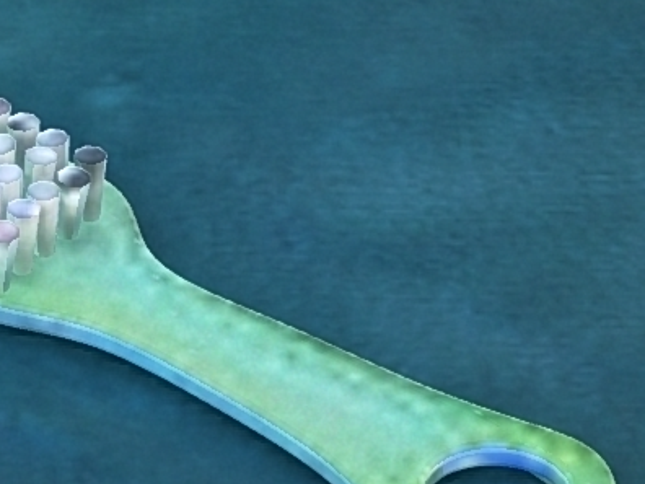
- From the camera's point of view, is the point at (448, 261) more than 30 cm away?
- yes
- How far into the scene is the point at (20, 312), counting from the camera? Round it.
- Approximately 53 cm.
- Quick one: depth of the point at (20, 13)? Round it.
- Somewhere near 60 cm.
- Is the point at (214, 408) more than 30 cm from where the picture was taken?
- yes
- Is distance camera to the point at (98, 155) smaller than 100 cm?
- yes
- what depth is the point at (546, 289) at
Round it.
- About 55 cm from the camera.
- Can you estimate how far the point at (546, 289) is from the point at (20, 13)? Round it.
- My estimate is 11 cm.
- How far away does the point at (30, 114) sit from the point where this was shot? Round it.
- 55 cm or so.
